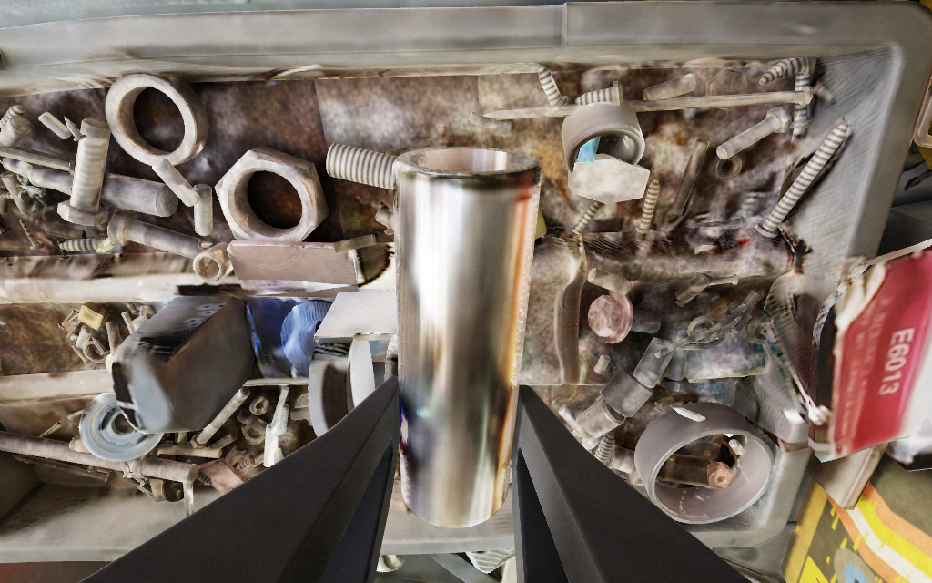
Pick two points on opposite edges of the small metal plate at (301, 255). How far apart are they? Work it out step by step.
Physical size: about 4.9 cm
Edge pixels: (233, 267), (357, 270)
Apparent size = sqrt((357 - 233)^2 + (270 - 267)^2) = 124 px
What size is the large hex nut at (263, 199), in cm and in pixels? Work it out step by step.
Physical size: about 3.7 cm
Edge pixels: (223, 213), (319, 181)
Apparent size = sqrt((319 - 223)^2 + (213 - 181)^2) = 101 px
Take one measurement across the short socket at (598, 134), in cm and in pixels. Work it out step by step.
Physical size: about 2.7 cm
Edge pixels: (562, 140), (640, 129)
Apparent size = sqrt((640 - 562)^2 + (140 - 129)^2) = 79 px
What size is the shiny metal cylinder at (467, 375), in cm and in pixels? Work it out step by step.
Physical size: about 8.4 cm
Edge pixels: (467, 146), (467, 527)
Apparent size = 527 - 146 = 381 px
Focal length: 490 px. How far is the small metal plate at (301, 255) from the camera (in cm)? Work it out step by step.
Depth = focal length * physical size / apparent size = 490 * 4.9 / 124 = 19.4 cm
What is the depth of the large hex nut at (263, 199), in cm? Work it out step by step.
Depth = focal length * physical size / apparent size = 490 * 3.7 / 101 = 18.0 cm
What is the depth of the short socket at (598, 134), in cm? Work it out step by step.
Depth = focal length * physical size / apparent size = 490 * 2.7 / 79 = 16.7 cm
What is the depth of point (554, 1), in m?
0.17
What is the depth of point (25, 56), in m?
0.15
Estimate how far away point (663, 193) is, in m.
0.19
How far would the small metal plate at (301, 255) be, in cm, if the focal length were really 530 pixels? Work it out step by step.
Depth = focal length * physical size / apparent size = 530 * 4.9 / 124 = 20.9 cm
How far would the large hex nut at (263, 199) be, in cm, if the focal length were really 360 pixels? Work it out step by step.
Depth = focal length * physical size / apparent size = 360 * 3.7 / 101 = 13.2 cm
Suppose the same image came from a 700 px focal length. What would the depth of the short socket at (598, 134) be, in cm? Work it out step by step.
Depth = focal length * physical size / apparent size = 700 * 2.7 / 79 = 23.9 cm
